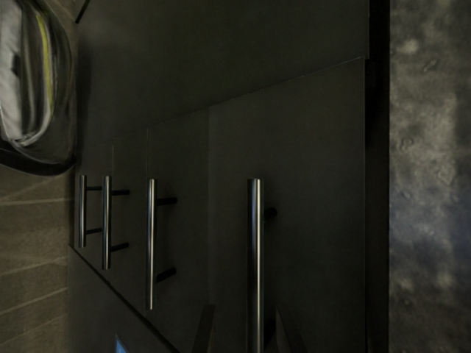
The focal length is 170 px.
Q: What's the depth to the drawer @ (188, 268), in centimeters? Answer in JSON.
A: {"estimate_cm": 21.1}
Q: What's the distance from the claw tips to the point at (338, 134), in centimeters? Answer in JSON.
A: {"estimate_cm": 13.1}
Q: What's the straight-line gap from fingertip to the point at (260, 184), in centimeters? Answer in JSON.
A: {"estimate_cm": 8.0}
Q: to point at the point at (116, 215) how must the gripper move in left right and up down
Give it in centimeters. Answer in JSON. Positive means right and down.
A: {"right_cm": -24.3, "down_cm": -0.9}
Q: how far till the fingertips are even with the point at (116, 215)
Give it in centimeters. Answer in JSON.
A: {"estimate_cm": 24.1}
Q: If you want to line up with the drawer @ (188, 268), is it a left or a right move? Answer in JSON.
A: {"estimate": "left"}
